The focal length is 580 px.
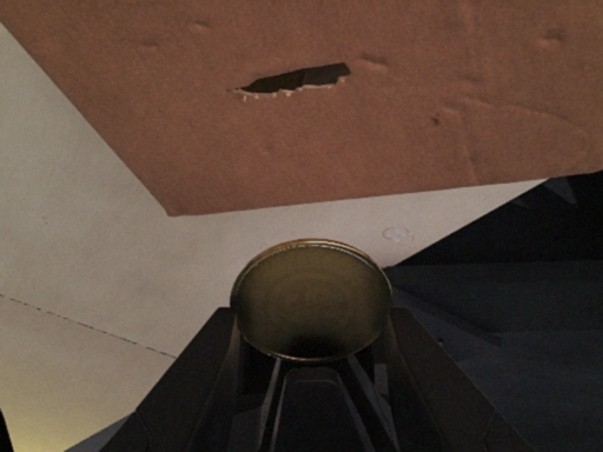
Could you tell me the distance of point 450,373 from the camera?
10.1cm

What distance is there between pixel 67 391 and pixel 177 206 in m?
0.861

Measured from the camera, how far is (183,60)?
19.9cm

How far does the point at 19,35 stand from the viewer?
0.202m

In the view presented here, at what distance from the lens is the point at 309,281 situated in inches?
4.56

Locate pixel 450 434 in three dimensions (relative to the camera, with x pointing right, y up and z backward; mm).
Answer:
(23, -32, -87)

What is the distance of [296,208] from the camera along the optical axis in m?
0.443

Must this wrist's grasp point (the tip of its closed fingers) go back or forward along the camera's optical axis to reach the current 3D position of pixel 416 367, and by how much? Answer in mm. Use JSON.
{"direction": "back", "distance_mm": 24}

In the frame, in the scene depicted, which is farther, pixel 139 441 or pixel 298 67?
pixel 298 67

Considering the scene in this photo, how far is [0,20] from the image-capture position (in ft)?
0.649

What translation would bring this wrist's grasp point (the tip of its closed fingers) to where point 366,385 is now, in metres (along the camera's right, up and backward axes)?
(0.016, -0.021, -0.026)

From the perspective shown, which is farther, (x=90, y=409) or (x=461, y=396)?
(x=90, y=409)

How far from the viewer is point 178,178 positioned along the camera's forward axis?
256mm

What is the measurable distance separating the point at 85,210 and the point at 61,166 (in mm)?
58

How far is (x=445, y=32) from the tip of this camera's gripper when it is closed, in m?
0.102

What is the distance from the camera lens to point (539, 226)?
1.740 ft

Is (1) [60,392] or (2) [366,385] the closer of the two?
(2) [366,385]

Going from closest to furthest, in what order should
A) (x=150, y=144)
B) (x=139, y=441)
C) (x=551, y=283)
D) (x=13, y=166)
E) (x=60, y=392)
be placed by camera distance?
1. (x=139, y=441)
2. (x=150, y=144)
3. (x=551, y=283)
4. (x=13, y=166)
5. (x=60, y=392)

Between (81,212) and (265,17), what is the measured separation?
0.372 metres

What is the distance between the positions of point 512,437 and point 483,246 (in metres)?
0.474

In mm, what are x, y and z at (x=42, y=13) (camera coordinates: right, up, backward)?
(-86, 71, -192)

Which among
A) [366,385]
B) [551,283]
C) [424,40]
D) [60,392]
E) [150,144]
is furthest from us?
[60,392]

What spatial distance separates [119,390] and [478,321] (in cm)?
66.0

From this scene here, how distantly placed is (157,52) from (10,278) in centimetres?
53.9

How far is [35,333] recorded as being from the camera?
0.781m

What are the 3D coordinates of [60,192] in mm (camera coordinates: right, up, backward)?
(-201, 28, -480)

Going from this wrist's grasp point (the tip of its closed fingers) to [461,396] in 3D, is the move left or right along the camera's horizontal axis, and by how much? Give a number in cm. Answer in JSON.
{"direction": "right", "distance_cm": 2.5}
